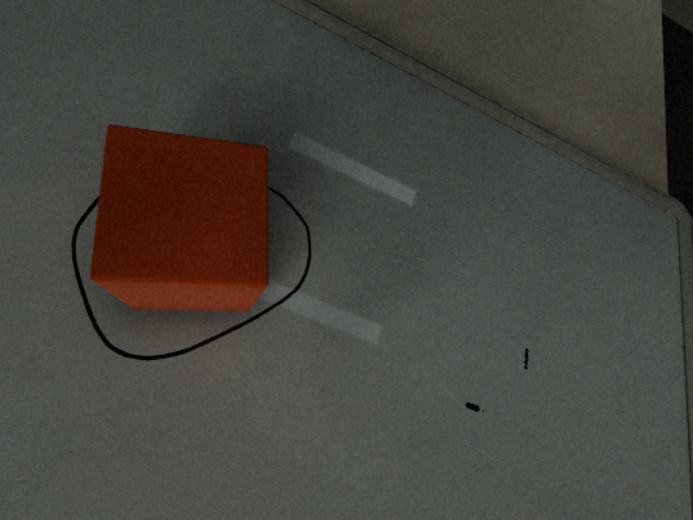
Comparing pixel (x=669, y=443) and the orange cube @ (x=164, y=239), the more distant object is pixel (x=669, y=443).
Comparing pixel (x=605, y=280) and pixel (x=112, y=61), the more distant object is pixel (x=605, y=280).
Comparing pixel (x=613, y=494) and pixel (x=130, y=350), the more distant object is pixel (x=613, y=494).
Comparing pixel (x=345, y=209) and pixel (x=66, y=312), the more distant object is pixel (x=345, y=209).
